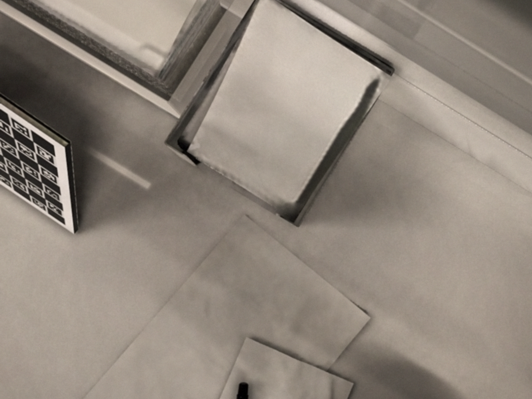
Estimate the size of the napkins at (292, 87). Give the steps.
Real size ≈ 15.5 cm
Edges: (231, 180), (327, 35)
Size in the image = √((327 - 231)² + (180 - 35)²) = 174 px
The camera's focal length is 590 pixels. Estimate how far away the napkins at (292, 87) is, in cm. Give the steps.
Distance = focal length · real size / size in the image = 590 · 15.5 / 174 = 52.6 cm
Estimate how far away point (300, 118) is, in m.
0.533
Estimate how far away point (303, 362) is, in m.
0.606
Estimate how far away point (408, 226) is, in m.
0.632
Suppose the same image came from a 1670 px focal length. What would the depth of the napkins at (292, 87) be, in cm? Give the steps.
Distance = focal length · real size / size in the image = 1670 · 15.5 / 174 = 148.8 cm
